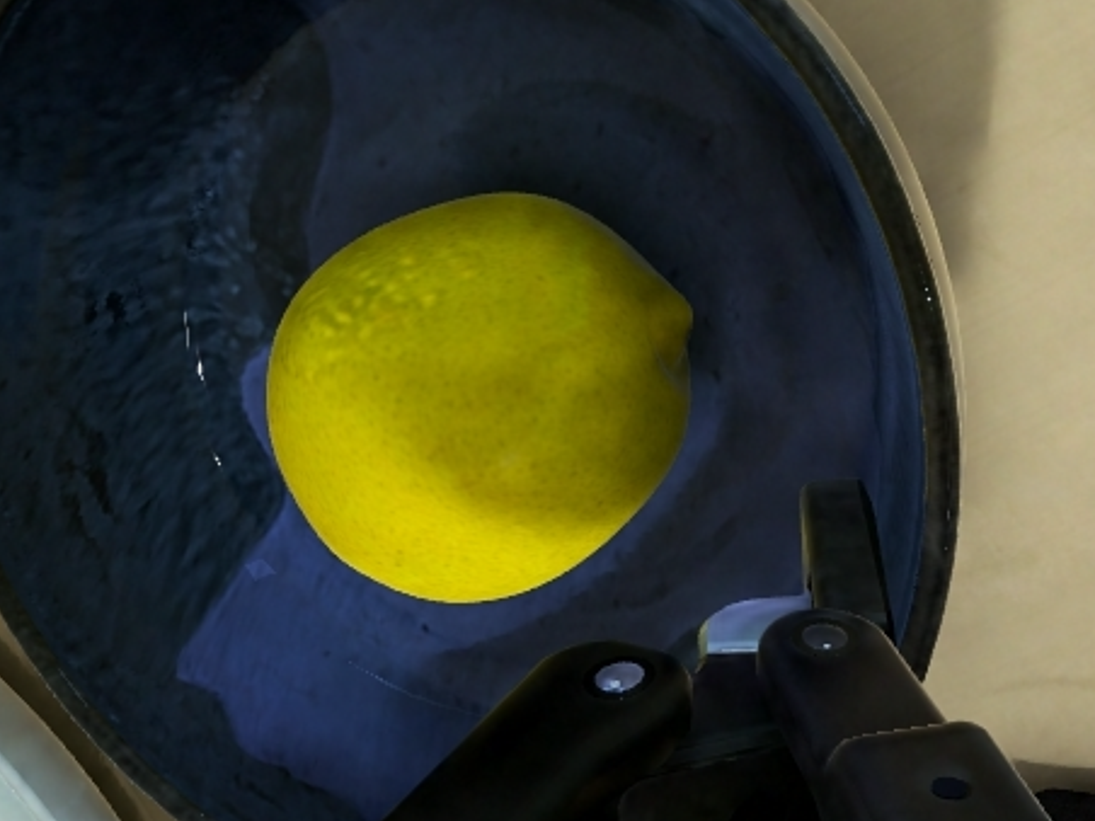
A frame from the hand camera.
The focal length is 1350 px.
Could a parallel gripper set to 3.7 in close around the yellow lemon?
yes

Depth reading at the yellow lemon? No need to be exact.
Its depth is about 8 in.

